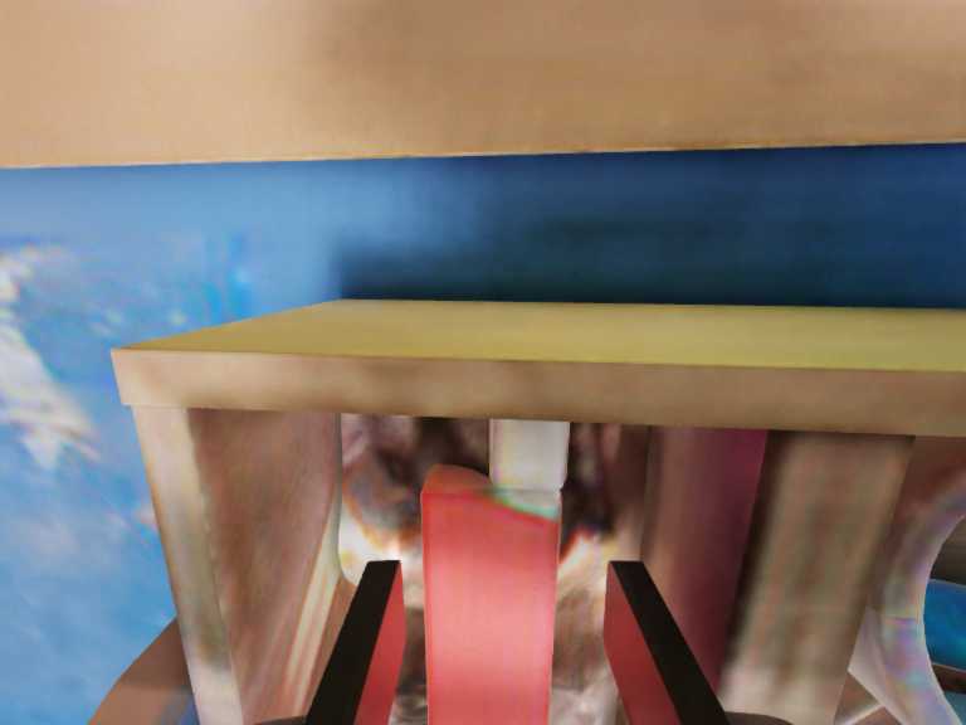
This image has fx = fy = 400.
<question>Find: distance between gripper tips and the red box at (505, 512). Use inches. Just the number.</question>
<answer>0.6</answer>
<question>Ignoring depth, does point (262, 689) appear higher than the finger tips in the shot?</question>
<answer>Nope</answer>
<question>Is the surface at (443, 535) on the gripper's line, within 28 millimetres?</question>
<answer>Yep</answer>
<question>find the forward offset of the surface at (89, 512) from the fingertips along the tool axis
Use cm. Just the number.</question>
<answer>7.4</answer>
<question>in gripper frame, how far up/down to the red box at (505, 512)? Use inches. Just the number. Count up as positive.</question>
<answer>0.5</answer>
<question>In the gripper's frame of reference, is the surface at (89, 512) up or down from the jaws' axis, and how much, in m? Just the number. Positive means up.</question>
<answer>-0.031</answer>
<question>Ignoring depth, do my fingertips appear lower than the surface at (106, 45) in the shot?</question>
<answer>Yep</answer>
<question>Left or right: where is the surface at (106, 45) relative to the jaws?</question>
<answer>left</answer>
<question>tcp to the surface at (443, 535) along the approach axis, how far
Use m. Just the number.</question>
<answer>0.011</answer>
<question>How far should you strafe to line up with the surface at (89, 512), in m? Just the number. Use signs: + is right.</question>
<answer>-0.169</answer>
